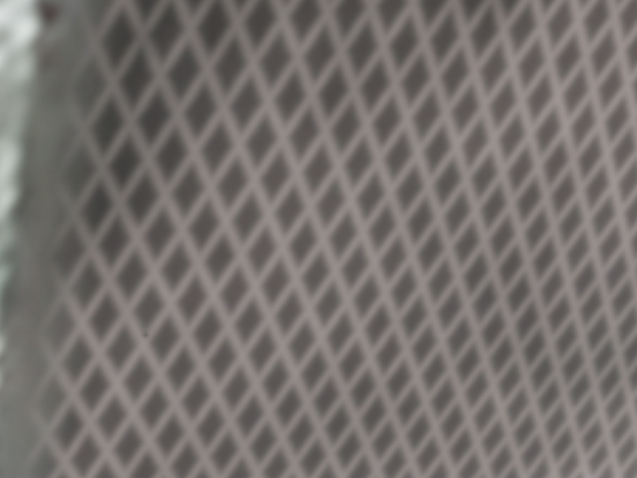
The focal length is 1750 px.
Prompt: Range to the spot at pixel <21, 1>? Answer in millimeters.
Response: 110 millimeters

Prompt: More than 70 millimeters between the camera and the spot at pixel <174, 176>? True or false?
Response: true

Prompt: If I'm looking through this camera, how far away is the spot at pixel <400, 69>? Answer in millimeters.
Response: 132 millimeters

Prompt: Please determine how far apart the spot at pixel <264, 473> and the spot at pixel <174, 176> are. Answer in millimeters.
Response: 35 millimeters

Prompt: The spot at pixel <46, 408>: more than 200 millimeters from the lens or not? True or false?
Response: false

